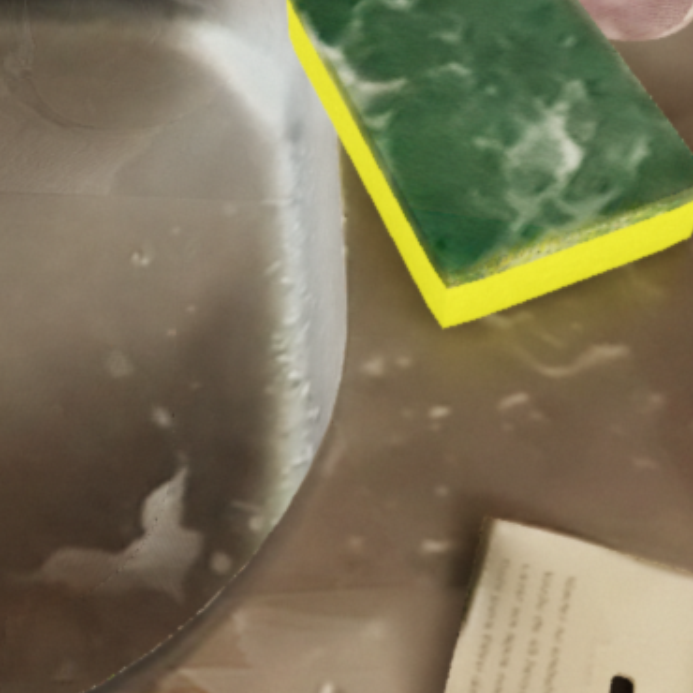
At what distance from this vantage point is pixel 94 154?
1.479 ft

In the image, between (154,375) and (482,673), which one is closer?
(482,673)

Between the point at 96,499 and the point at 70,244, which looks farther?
the point at 70,244

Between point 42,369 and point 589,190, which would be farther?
point 42,369

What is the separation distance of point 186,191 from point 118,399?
0.297ft

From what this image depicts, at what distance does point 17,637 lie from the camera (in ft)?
1.166

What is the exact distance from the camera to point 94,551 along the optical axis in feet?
1.209

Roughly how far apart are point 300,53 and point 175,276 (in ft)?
0.378

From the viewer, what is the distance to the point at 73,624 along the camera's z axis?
0.357 meters

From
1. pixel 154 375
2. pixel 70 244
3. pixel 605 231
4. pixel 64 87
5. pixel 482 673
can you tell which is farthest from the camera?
pixel 64 87

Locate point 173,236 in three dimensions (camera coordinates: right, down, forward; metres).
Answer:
(-0.065, -0.041, 0.429)

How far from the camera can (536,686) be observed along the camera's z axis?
9.66 inches

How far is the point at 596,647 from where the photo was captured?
9.83 inches

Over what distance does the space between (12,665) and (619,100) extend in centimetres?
24.1

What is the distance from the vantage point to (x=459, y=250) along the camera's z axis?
10.88 inches

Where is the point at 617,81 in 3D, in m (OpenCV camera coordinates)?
(0.073, -0.071, 0.303)

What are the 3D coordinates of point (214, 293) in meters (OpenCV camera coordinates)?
(-0.048, -0.019, 0.415)

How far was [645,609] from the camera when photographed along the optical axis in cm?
25.4

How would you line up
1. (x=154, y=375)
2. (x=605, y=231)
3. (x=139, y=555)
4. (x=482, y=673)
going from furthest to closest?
(x=154, y=375), (x=139, y=555), (x=605, y=231), (x=482, y=673)

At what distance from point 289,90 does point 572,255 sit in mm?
196

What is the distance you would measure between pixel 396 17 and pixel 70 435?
0.178 meters

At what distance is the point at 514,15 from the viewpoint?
1.037ft

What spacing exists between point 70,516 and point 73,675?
0.051 m
